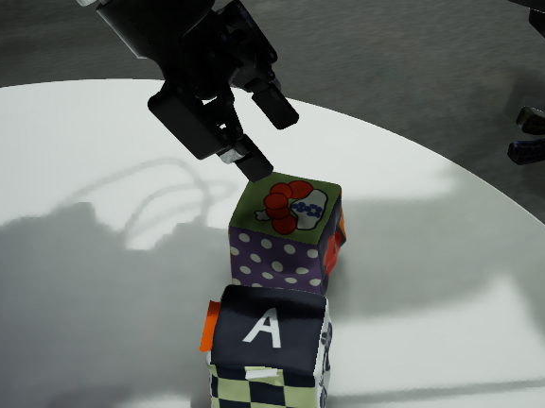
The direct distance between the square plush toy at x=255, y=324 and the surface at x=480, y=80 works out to 1.8m.
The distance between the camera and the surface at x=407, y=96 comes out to 2.3m.
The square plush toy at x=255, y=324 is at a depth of 0.6m.
